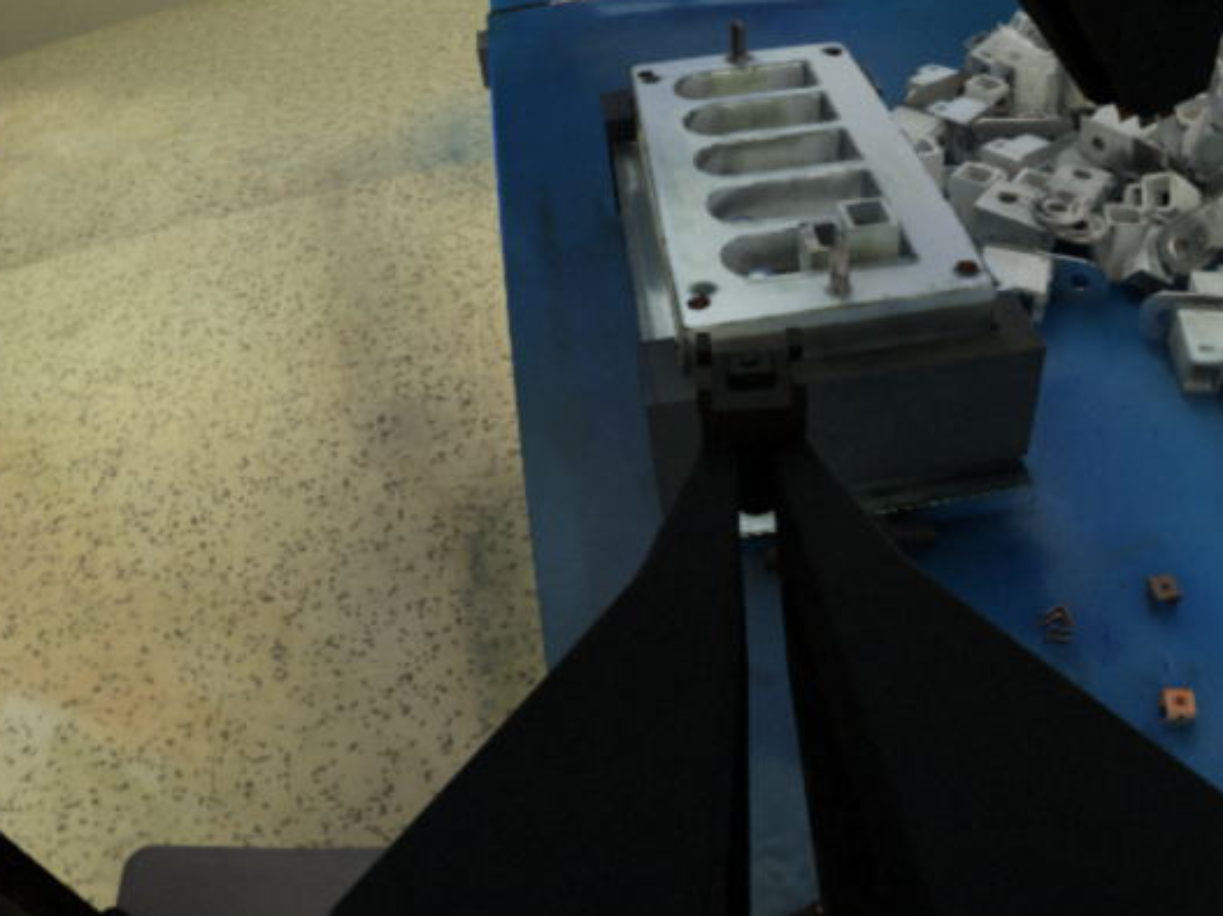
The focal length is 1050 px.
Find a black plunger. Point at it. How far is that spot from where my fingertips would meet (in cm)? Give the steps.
Where the fingertips would meet: pixel (754, 475), depth ~ 11.8 cm
Black plunger: pixel (745, 387), depth ~ 10.2 cm
Forward = object depth - fingertip depth = 10.2 - 11.8 = -1.6 cm
Right of the fingertips ~ -0.2 cm
Down from the fingertips ~ -1.0 cm
Total distance = sqrt(forward**2 + right**2 + down**2) = sqrt((-1.6)**2 + (-0.2)**2 + (-1.0)**2) = 1.9 cm
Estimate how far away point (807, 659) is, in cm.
10.3
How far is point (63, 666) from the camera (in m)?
1.287
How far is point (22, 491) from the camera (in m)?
1.566
